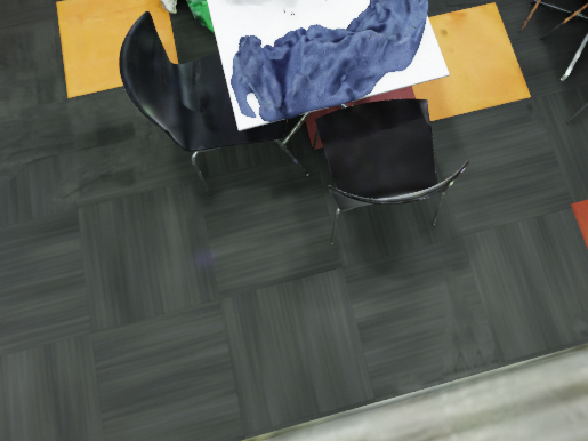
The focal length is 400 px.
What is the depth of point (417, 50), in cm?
142.4
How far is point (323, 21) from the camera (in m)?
1.45
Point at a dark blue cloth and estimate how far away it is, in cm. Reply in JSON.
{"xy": [389, 15], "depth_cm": 139.1}
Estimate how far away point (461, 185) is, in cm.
207.4
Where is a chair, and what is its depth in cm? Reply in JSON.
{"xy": [393, 165], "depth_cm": 164.6}
